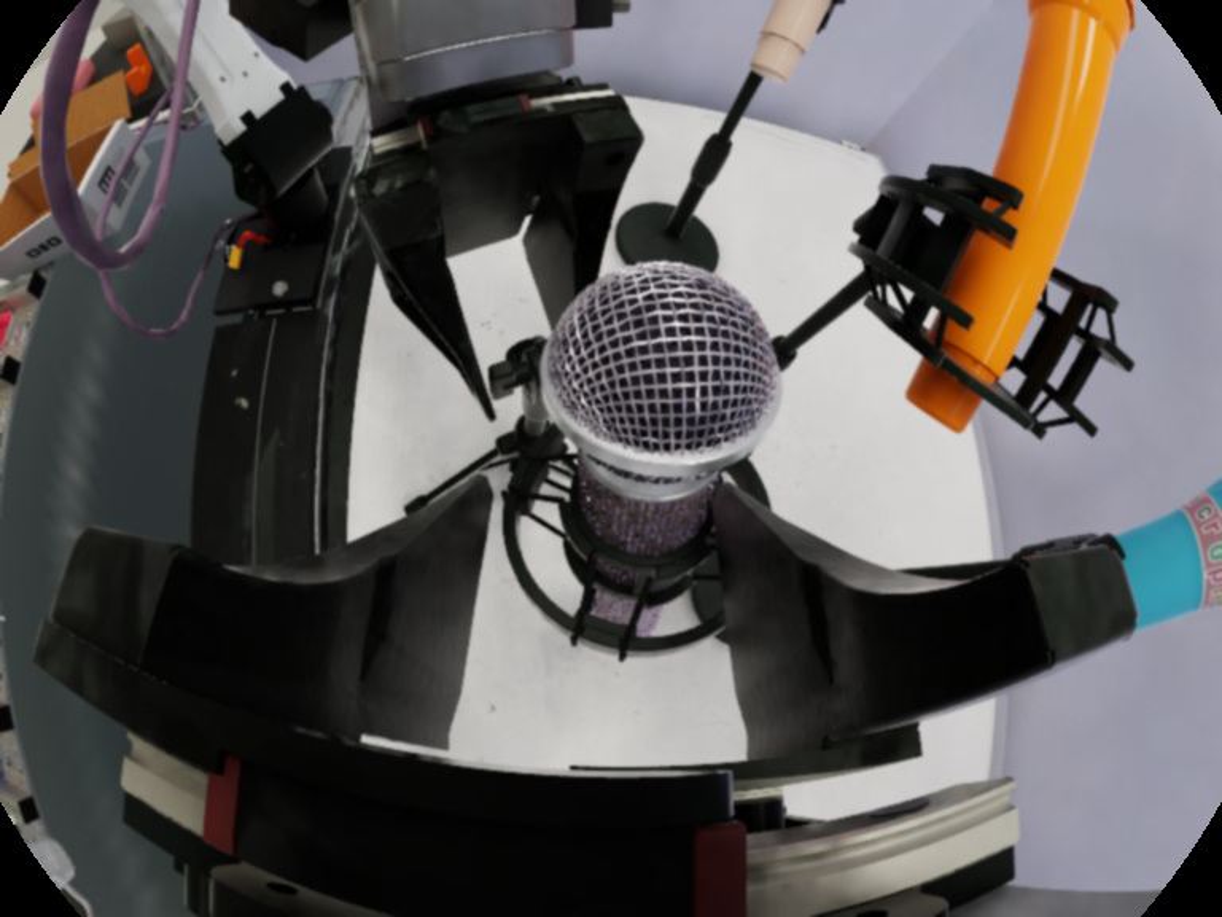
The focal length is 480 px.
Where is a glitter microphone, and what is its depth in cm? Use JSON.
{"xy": [659, 432], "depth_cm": 8.9}
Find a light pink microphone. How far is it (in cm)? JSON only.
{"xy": [785, 48], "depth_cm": 18.7}
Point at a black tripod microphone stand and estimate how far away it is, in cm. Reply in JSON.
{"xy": [538, 451], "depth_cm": 17.6}
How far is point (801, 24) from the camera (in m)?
0.175
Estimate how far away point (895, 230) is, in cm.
11.8
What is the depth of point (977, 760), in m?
0.410
